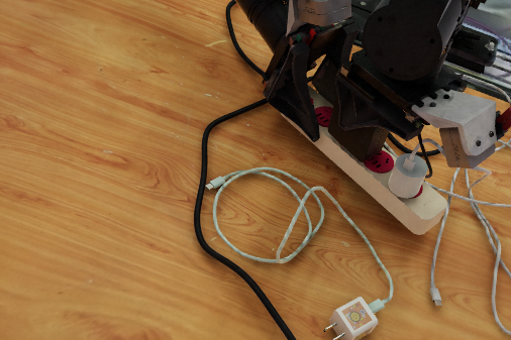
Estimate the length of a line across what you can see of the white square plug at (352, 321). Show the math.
Actual span ≈ 4.2 cm
Opposite edges: (336, 331), (370, 310)
Span in pixels = √((370 − 336)² + (331 − 310)²) = 40 px
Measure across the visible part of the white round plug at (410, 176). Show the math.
Actual span ≈ 3.4 cm
Opposite edges: (392, 170), (422, 181)
Span in pixels = √((422 − 392)² + (181 − 170)²) = 32 px
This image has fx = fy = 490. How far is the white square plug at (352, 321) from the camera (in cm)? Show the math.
Distance from the camera = focal length × actual span / span in pixels = 490 × 4.2 / 40 = 51.5 cm
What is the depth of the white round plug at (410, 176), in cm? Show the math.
Distance from the camera = focal length × actual span / span in pixels = 490 × 3.4 / 32 = 52.1 cm
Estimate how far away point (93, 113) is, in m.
0.588
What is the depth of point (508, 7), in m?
0.919
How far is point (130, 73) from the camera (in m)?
0.637
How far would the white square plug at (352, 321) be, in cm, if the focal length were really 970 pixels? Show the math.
Distance from the camera = focal length × actual span / span in pixels = 970 × 4.2 / 40 = 101.8 cm
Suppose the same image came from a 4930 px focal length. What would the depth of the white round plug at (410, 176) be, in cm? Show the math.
Distance from the camera = focal length × actual span / span in pixels = 4930 × 3.4 / 32 = 523.8 cm
